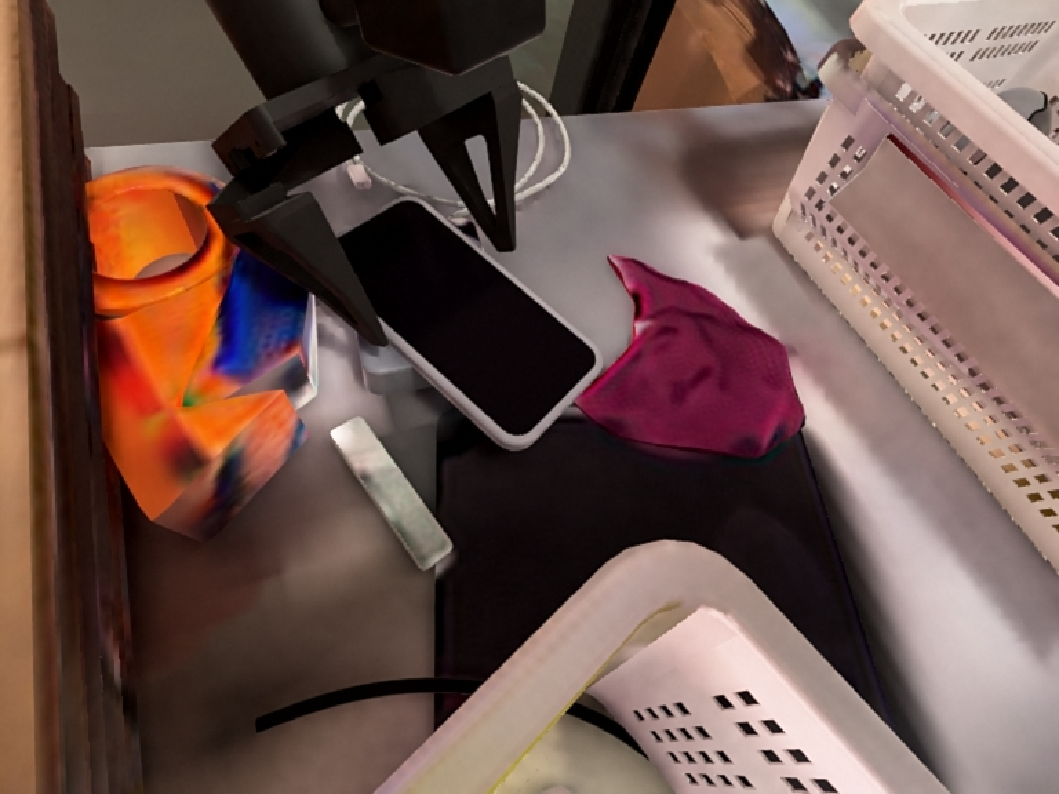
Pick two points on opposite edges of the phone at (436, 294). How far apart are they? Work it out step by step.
True size ≈ 15.2 cm
Edges: (357, 222), (563, 410)
Size in the image = √((563 - 357)² + (410 - 222)²) = 279 px
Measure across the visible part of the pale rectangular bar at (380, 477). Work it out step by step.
True size ≈ 8.2 cm
Edges: (342, 424), (438, 559)
Size in the image = √((438 - 342)² + (559 - 424)²) = 166 px
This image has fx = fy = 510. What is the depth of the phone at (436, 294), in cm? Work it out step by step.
Depth = focal length · true size / size in the image = 510 · 15.2 / 279 = 27.8 cm
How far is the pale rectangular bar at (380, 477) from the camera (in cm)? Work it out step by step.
Depth = focal length · true size / size in the image = 510 · 8.2 / 166 = 25.2 cm
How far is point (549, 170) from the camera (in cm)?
38.2
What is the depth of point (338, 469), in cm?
25.4
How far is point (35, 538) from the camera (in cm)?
10.3
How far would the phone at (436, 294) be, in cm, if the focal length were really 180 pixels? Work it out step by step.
Depth = focal length · true size / size in the image = 180 · 15.2 / 279 = 9.8 cm
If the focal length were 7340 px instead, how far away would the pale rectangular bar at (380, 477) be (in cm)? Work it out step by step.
Depth = focal length · true size / size in the image = 7340 · 8.2 / 166 = 362.6 cm
